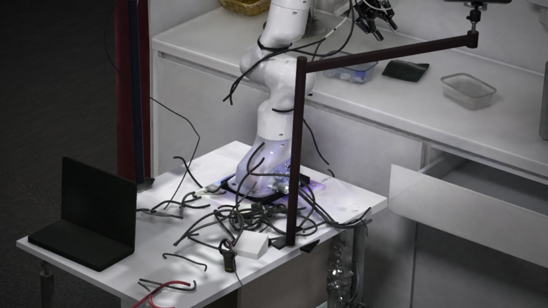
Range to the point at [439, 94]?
4.94m

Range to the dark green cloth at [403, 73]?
5.06m

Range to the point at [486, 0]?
4.05m

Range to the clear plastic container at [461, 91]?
4.97m

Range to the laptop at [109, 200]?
4.28m

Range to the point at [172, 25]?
5.37m

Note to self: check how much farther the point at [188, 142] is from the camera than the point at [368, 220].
0.86m

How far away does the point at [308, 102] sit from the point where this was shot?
5.01m

